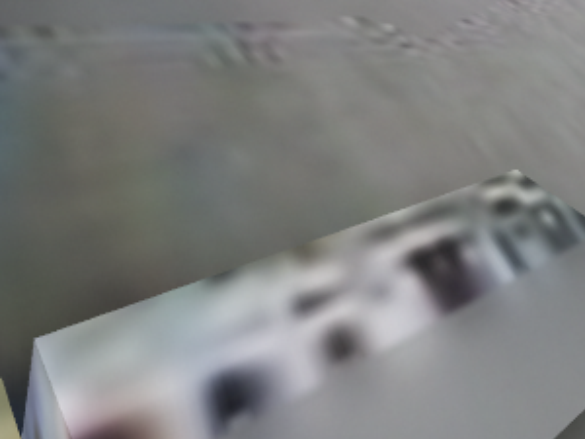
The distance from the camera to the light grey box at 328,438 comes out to 77 millimetres.
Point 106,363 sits 75 millimetres from the camera.
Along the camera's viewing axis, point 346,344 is 86 millimetres out.
